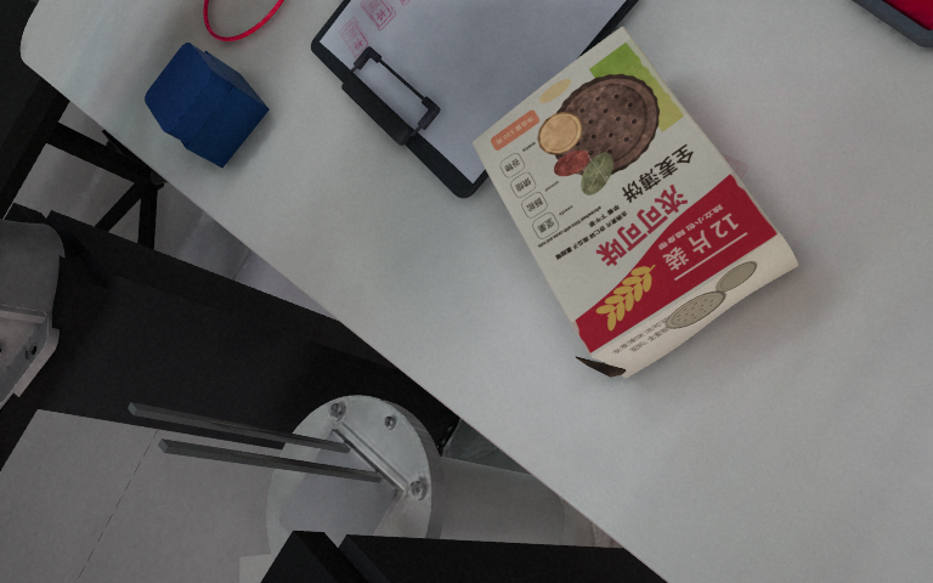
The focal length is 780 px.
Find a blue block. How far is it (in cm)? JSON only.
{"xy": [186, 94], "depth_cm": 58.9}
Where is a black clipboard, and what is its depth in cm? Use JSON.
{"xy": [447, 175], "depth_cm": 49.8}
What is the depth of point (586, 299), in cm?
37.1
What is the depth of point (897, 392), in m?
0.335
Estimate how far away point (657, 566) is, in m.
0.366
